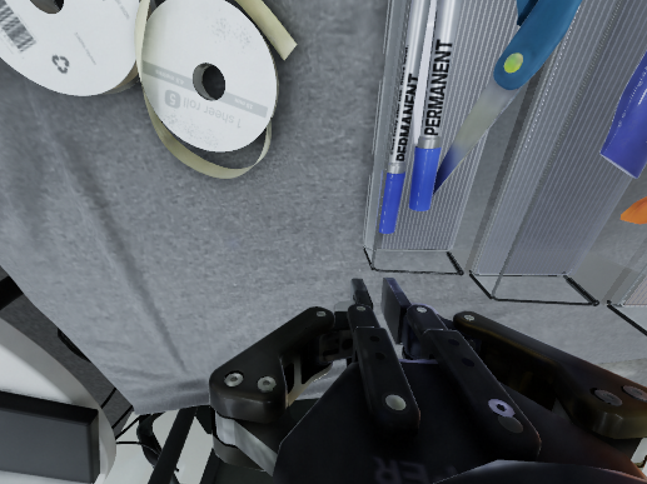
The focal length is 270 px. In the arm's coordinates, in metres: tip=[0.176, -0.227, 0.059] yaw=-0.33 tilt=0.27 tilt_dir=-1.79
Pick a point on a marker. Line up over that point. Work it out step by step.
Marker: at (449, 3)
Where the gripper would land: (355, 231)
Error right in the picture ≈ 0.032 m
Error up in the picture ≈ 0.150 m
Picture right, in the arm's axes = (cos(yaw), sin(yaw)) = (cos(-0.33), sin(-0.33)) = (0.946, -0.324)
Picture up, in the arm's axes = (-sin(yaw), cos(yaw)) = (0.324, 0.946)
Move = error right × picture right + error up × picture up = 0.032 × (0.946, -0.324) + 0.150 × (0.324, 0.946) = (0.079, 0.132) m
New position = tip + move = (0.176, -0.227) + (0.079, 0.132) = (0.255, -0.095) m
Length of the move = √(0.079² + 0.132²) = 0.154 m
Lined up before the move (within 0.02 m)? 0.154 ≥ 0.02, so no
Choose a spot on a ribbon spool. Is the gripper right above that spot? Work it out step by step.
Ribbon spool: at (170, 39)
Where the gripper would land: (355, 231)
Error right in the picture ≈ -0.122 m
Error up in the picture ≈ 0.131 m
Picture right, in the arm's axes = (cos(yaw), sin(yaw)) = (cos(-0.33), sin(-0.33)) = (0.946, -0.324)
Picture up, in the arm's axes = (-sin(yaw), cos(yaw)) = (0.324, 0.946)
Move = error right × picture right + error up × picture up = -0.122 × (0.946, -0.324) + 0.131 × (0.324, 0.946) = (-0.073, 0.163) m
New position = tip + move = (0.176, -0.227) + (-0.073, 0.163) = (0.103, -0.064) m
Length of the move = √((-0.073)² + 0.163²) = 0.179 m
Lined up (within 0.02 m)? 0.179 ≥ 0.02, so no
